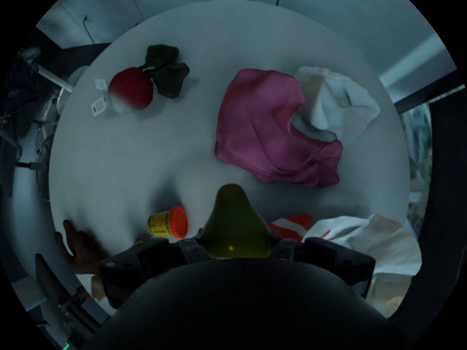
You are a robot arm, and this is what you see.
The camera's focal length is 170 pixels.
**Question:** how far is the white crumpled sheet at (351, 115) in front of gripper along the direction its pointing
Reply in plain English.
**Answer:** Approx. 120mm.

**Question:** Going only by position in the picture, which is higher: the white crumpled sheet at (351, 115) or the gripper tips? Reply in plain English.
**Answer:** In the picture, the white crumpled sheet at (351, 115) appears higher than the gripper tips.

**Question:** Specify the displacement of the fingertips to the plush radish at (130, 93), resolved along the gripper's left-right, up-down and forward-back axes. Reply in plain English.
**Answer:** Head 157mm to the left, 188mm up and 32mm forward.

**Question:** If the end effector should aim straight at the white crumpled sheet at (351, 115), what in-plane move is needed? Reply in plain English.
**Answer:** Move 251mm to the right and 198mm up to align with the white crumpled sheet at (351, 115).

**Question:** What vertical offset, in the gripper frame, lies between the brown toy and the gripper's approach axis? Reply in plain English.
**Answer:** Jog 100mm down.

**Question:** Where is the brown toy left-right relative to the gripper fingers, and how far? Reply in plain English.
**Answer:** That's 301mm to the left.

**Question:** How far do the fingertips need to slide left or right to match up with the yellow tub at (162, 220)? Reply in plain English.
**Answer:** 111mm to the left, approximately.

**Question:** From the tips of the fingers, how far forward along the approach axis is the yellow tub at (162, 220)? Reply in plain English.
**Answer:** Roughly 78mm.

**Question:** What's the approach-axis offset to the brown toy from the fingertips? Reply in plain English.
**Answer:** The brown toy is 63mm ahead.

